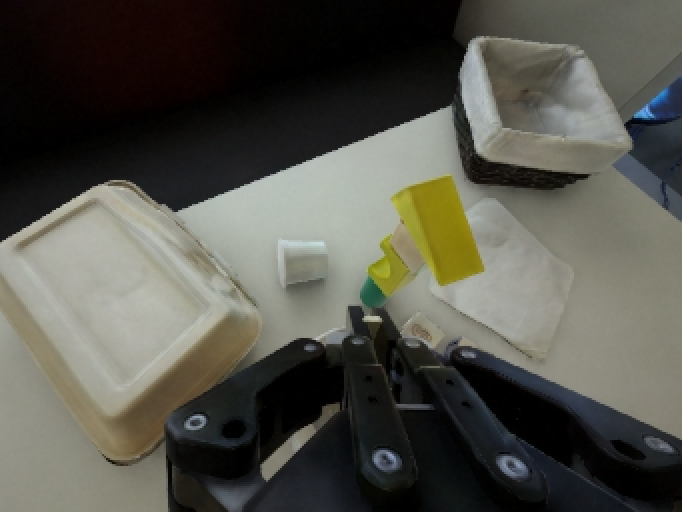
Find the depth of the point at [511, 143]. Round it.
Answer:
34 centimeters.
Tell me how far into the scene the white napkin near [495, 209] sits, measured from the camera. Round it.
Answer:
40 centimeters.
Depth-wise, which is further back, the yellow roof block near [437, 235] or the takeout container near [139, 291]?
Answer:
The takeout container.
